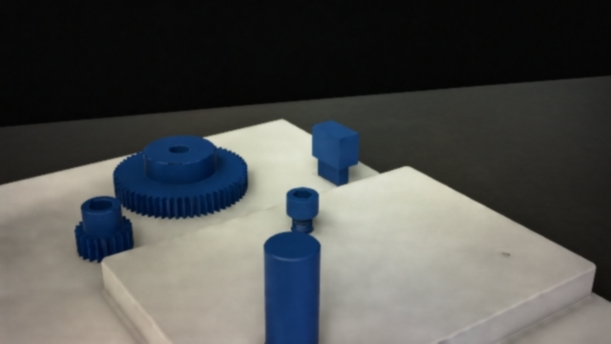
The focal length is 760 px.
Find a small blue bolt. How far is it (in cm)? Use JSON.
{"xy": [304, 206], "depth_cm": 28.9}
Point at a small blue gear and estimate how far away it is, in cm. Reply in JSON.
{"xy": [94, 235], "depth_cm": 30.0}
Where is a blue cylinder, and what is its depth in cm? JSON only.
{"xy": [300, 325], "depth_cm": 22.2}
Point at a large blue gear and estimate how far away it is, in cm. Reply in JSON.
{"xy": [156, 180], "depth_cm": 34.5}
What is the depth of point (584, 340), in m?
0.259
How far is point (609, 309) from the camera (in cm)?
27.6
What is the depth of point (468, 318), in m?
0.247
